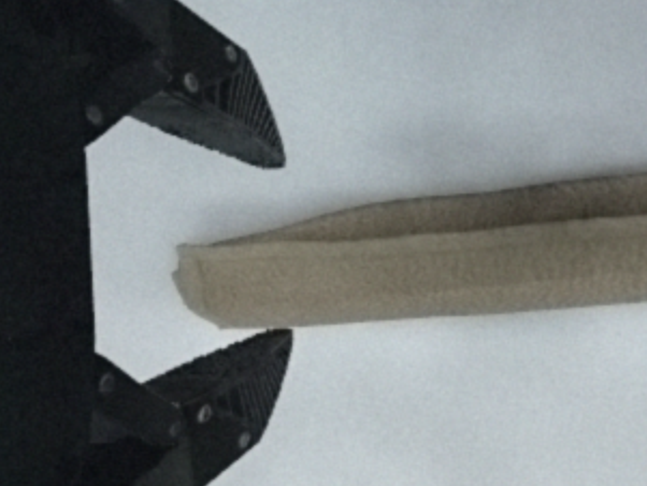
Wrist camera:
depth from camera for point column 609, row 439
32.1 cm
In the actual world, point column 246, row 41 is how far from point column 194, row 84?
15.3 cm
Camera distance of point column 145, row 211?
35.6 cm
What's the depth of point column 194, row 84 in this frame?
13.3 cm
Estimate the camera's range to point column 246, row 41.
26.9 cm
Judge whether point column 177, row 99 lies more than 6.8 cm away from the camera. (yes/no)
yes
